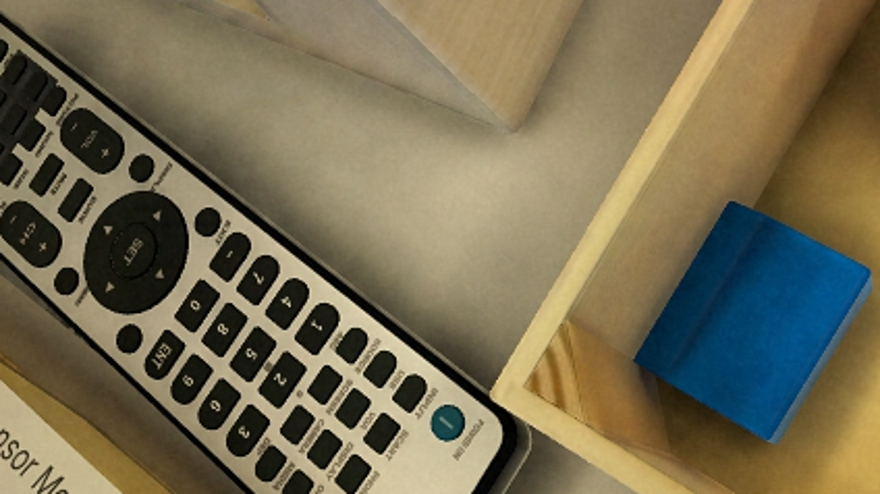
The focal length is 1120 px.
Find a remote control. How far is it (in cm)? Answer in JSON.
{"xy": [79, 225], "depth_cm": 27.0}
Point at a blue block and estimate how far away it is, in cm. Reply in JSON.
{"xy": [748, 291], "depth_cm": 20.5}
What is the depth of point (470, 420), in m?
0.222
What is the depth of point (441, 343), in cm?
25.2
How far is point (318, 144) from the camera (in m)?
0.276
